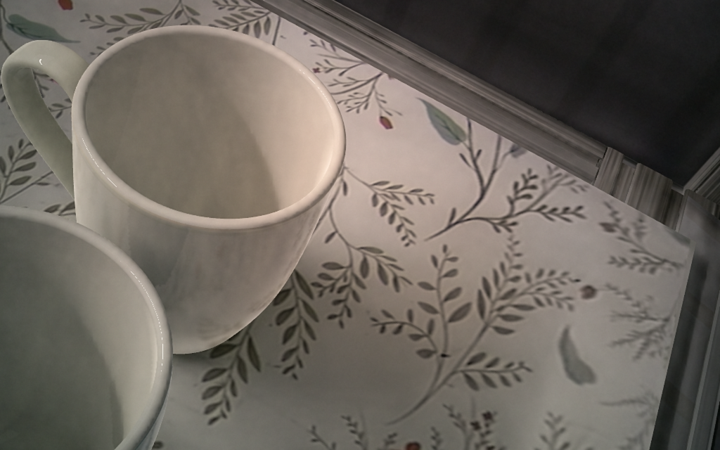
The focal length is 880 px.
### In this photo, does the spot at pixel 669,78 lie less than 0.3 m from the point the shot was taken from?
no

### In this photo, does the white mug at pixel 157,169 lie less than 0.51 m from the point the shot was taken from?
yes

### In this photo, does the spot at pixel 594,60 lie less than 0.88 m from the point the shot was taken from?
yes

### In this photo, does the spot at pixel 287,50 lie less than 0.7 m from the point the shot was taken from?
yes

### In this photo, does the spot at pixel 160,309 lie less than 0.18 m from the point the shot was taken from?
no

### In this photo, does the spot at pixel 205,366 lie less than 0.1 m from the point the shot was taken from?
no

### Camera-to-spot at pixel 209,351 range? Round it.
roughly 0.34 m

